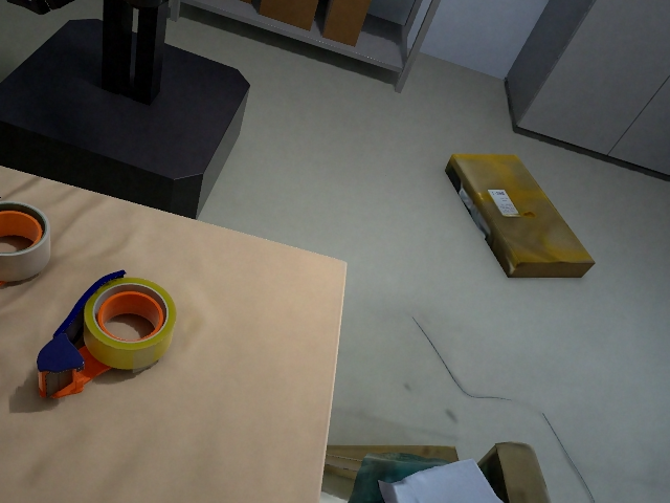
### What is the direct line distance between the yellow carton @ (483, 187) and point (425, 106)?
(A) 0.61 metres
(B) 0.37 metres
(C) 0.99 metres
(A)

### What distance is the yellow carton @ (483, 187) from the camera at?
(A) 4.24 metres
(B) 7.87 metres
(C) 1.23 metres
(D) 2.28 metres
(D)

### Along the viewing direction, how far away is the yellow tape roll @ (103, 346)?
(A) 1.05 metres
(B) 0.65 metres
(B)

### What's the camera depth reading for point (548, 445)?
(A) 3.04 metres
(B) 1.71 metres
(B)

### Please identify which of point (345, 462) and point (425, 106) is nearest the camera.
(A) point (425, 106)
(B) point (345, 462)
(B)

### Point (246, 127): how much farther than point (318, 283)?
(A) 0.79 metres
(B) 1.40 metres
(B)

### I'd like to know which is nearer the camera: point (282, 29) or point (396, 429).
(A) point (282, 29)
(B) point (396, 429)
(B)

